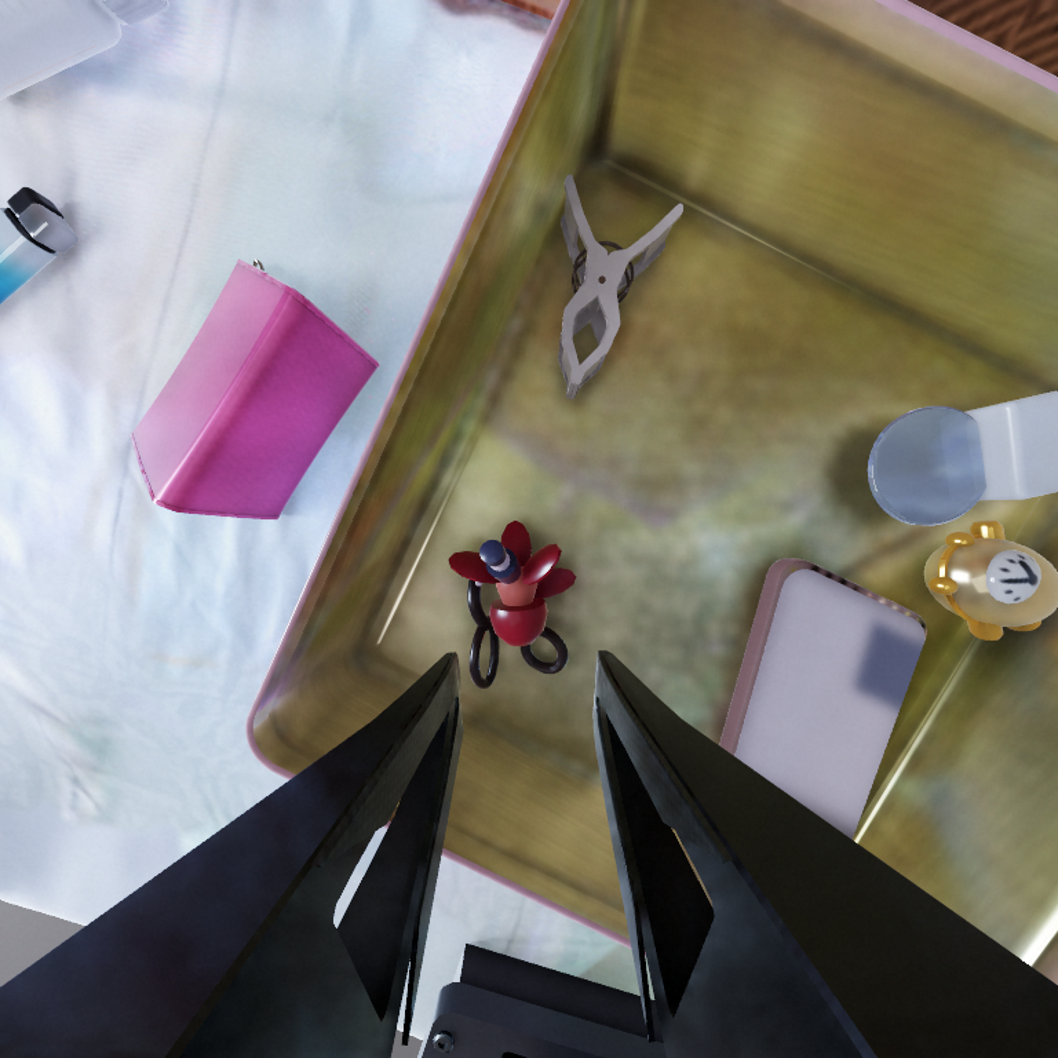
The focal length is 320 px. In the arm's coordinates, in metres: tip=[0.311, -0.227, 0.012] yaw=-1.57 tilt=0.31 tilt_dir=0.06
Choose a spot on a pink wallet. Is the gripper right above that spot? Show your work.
Pink wallet: at (241, 401)
Where the gripper would land: (527, 619)
Error right in the image: about -0.105 m
Error up in the image: about 0.089 m
Image right, in the arm's axes = (cos(yaw), sin(yaw)) = (cos(-1.57), sin(-1.57)) = (0.001, -1.000)
Image up, in the arm's axes = (-sin(yaw), cos(yaw)) = (1.000, 0.001)
Move = error right * image right + error up * image up = -0.105 * (0.001, -1.000) + 0.089 * (1.000, 0.001) = (0.089, 0.105) m
Target = tip + move = (0.311, -0.227) + (0.089, 0.105) = (0.400, -0.122) m
Distance to move = sqrt(0.089^2 + 0.105^2) = 0.138 m
Lined up (within 0.02 m)? 0.138 >= 0.02, so no
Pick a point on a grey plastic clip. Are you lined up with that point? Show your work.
Grey plastic clip: at (590, 309)
Where the gripper would land: (527, 619)
Error right in the image: about 0.031 m
Error up in the image: about 0.143 m
Image right, in the arm's axes = (cos(yaw), sin(yaw)) = (cos(-1.57), sin(-1.57)) = (0.001, -1.000)
Image up, in the arm's axes = (-sin(yaw), cos(yaw)) = (1.000, 0.001)
Move = error right * image right + error up * image up = 0.031 * (0.001, -1.000) + 0.143 * (1.000, 0.001) = (0.143, -0.031) m
Target = tip + move = (0.311, -0.227) + (0.143, -0.031) = (0.454, -0.258) m
Distance to move = sqrt(0.143^2 + (-0.031)^2) = 0.146 m
Lined up (within 0.02 m)? 0.146 >= 0.02, so no
